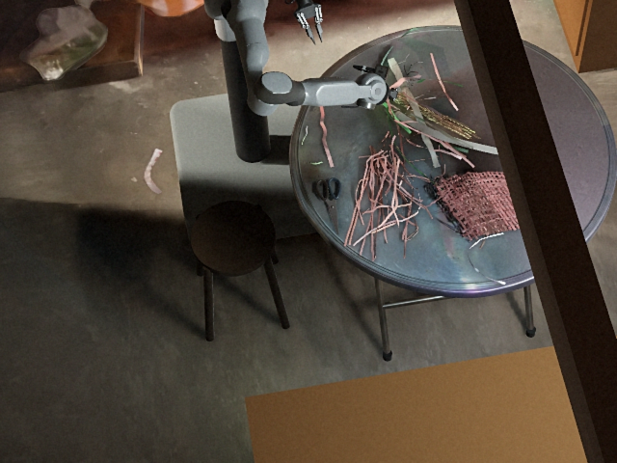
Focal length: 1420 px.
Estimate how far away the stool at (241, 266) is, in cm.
526.9
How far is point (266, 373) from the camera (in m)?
5.08
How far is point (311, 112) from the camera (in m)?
4.69
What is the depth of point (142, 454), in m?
4.93
